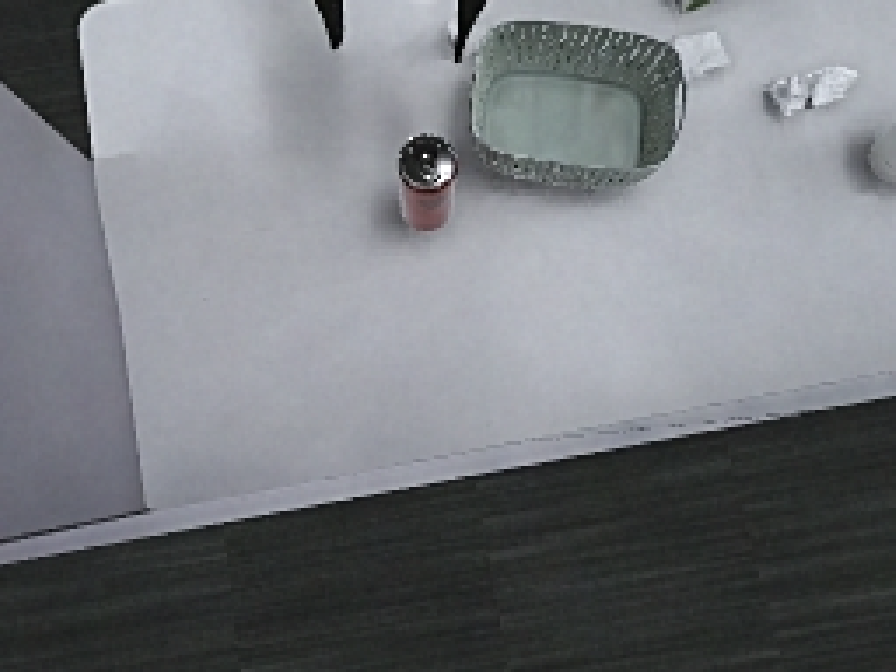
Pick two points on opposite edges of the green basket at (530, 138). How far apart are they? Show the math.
Actual span: about 17.2 cm
Opposite edges: (570, 184), (585, 24)
Apparent span = sqrt((585 - 570)^2 + (184 - 24)^2) = 161 px
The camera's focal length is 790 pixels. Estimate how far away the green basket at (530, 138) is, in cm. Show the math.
Depth = focal length * actual span / apparent span = 790 * 17.2 / 161 = 84.4 cm
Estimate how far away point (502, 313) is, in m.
0.856
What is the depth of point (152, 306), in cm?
86.9
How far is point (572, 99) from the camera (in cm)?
90.0
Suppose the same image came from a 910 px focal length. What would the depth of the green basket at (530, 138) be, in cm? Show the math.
Depth = focal length * actual span / apparent span = 910 * 17.2 / 161 = 97.2 cm
